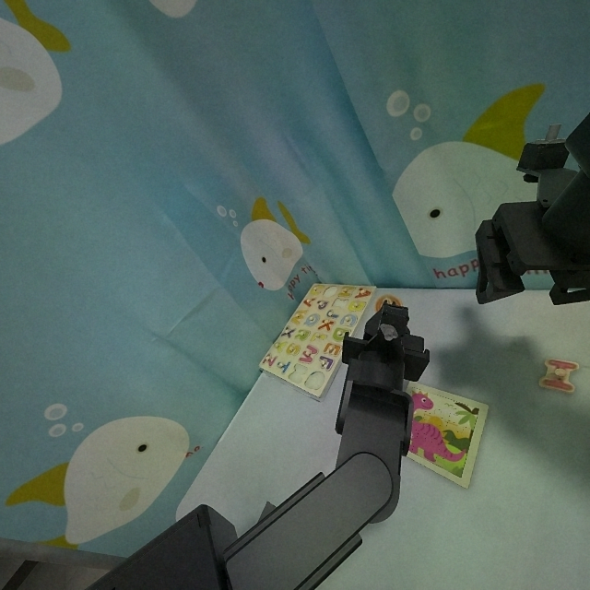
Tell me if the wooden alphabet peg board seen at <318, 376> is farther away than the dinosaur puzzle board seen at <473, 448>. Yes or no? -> yes
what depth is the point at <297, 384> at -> Approximately 544 millimeters.
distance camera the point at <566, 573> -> The point at <566, 573> sits about 229 millimeters away.
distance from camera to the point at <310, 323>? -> The depth is 658 millimeters.
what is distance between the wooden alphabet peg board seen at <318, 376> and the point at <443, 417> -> 235 millimeters or so.
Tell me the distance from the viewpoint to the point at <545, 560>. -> Close to 240 millimeters.
